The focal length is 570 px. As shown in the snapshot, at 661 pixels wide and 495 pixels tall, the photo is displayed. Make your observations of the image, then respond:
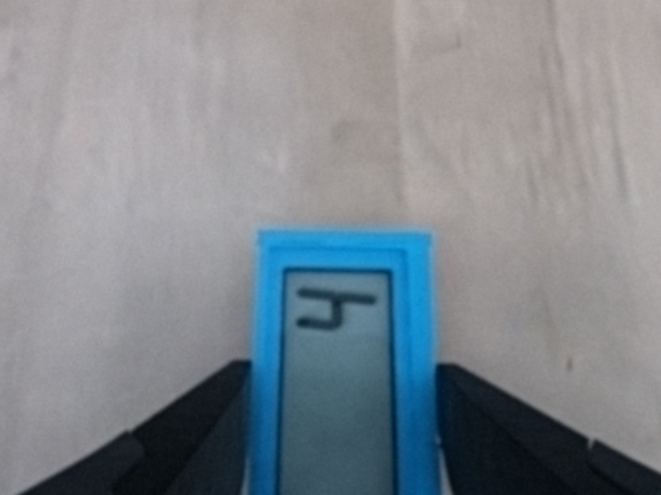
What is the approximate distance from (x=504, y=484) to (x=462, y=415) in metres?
0.014

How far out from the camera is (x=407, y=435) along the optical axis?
0.101 m

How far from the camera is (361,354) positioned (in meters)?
0.106

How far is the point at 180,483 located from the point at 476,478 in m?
0.044

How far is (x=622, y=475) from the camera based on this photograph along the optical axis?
2.57 inches

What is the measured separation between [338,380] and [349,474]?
16mm

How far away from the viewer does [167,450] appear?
6.8 cm

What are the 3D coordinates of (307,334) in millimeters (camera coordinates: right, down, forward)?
(-5, 16, 106)

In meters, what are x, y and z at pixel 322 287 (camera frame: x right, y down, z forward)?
(-0.002, 0.008, 0.109)

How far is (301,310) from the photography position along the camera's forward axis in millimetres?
108

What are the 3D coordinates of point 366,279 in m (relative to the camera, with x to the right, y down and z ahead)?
(0.006, 0.006, 0.110)

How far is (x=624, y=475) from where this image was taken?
6.5 cm

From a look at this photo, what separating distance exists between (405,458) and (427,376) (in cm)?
1.4

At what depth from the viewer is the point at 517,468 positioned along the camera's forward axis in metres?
0.074

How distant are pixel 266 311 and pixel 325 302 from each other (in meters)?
0.011

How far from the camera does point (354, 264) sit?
0.109 metres

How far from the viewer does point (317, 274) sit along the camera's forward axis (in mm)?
109
